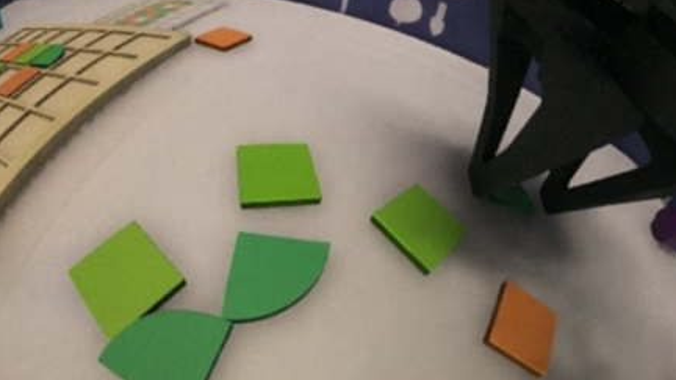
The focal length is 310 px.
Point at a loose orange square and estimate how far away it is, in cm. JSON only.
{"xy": [509, 330], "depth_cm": 8.1}
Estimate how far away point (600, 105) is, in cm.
4.3
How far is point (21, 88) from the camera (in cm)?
8.7
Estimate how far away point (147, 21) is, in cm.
16.6
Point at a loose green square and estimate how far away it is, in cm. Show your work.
Position in the image: (258, 172)
Edges: (237, 177), (315, 172)
Apparent size = √((315 - 237)² + (177 - 172)²) = 78 px
Actual size ≈ 2.6 cm
Depth = focal length × actual size / apparent size = 310 × 2.6 / 78 = 10.3 cm
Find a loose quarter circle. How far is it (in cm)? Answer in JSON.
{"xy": [290, 261], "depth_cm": 7.9}
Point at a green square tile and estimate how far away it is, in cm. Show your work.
Position in the image: (404, 218)
Edges: (392, 199), (447, 253)
Apparent size = √((447 - 392)² + (253 - 199)²) = 77 px
Actual size ≈ 2.6 cm
Depth = focal length × actual size / apparent size = 310 × 2.6 / 77 = 10.5 cm
